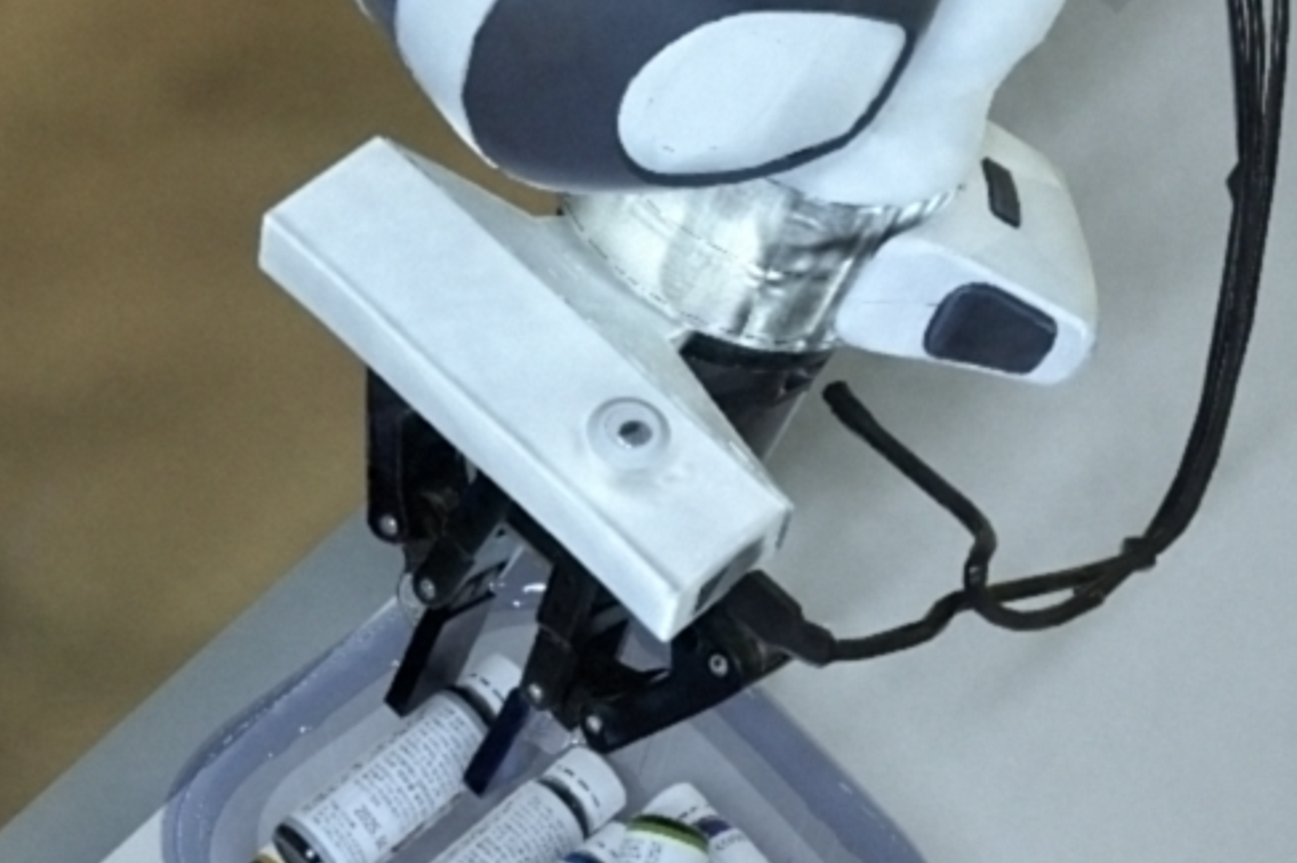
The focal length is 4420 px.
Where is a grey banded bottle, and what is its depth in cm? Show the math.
Location: (376, 781)
Edge pixels: (360, 753), (420, 825)
Span in the image = √((420 − 360)² + (825 − 753)²) = 94 px
Real span ≈ 2.4 cm
Distance from the camera = focal length × real span ÷ span in the image = 4420 × 2.4 ÷ 94 = 112.9 cm
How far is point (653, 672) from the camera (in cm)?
111.7
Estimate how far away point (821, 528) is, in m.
1.29
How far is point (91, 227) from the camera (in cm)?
226.6
